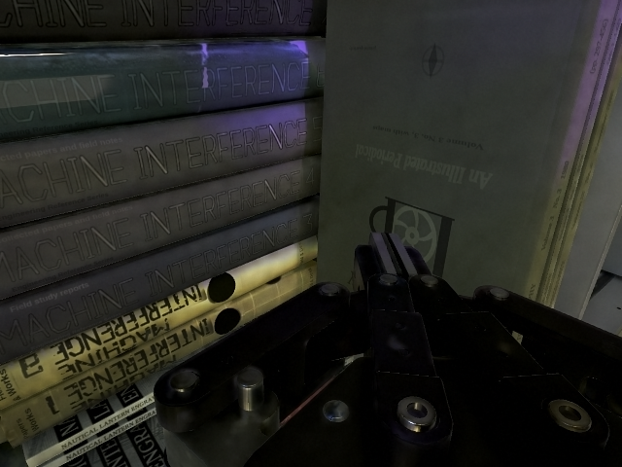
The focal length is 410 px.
I want to know the distance between the gripper fingertips and the cream volume at (77, 352). Give it in centimetres. Roughly is fine.
Answer:
21
Report the horizontal and vertical correction that brings the gripper in line with the white journal at (71, 451). Give it in centimetres. Roughly is fine.
Answer:
left 18 and down 16
Along the gripper's forward direction, how far do the fingertips have left to the cream book at (233, 315) in centimetres? Roughly is fine.
Answer:
13
